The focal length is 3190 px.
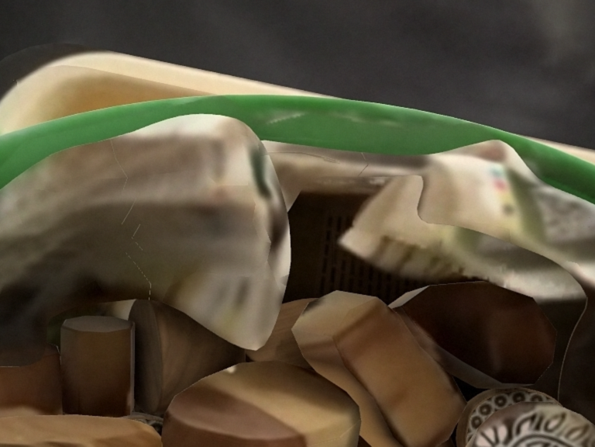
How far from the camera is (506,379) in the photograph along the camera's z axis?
109.9cm

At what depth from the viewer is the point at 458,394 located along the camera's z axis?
1.106 meters

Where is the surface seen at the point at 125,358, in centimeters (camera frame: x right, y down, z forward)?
(-6.1, 4.7, 112.5)

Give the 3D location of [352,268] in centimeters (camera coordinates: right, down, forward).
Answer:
(2.0, 1.6, 115.1)

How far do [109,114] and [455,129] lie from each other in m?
0.123

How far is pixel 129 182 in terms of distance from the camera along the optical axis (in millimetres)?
1095

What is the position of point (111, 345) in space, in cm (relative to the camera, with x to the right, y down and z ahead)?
(-6.5, 4.3, 111.9)

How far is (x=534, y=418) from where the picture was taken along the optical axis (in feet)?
3.543

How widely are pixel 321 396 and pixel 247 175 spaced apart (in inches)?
3.17

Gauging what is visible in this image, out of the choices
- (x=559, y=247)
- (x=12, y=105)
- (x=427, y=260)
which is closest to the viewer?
(x=559, y=247)

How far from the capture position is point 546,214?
1.078m

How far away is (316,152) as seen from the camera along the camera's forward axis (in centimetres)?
112.3

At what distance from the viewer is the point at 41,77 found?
1379 millimetres

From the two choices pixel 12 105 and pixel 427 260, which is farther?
pixel 12 105

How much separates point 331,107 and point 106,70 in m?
0.262

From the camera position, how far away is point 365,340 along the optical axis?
1.089 meters

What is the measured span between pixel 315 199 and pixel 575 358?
0.363 ft

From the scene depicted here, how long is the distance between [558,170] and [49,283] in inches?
7.29

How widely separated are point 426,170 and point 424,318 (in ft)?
0.167

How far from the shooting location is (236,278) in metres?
1.096

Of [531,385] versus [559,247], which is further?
[531,385]

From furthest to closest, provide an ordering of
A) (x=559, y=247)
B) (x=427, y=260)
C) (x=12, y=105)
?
(x=12, y=105)
(x=427, y=260)
(x=559, y=247)
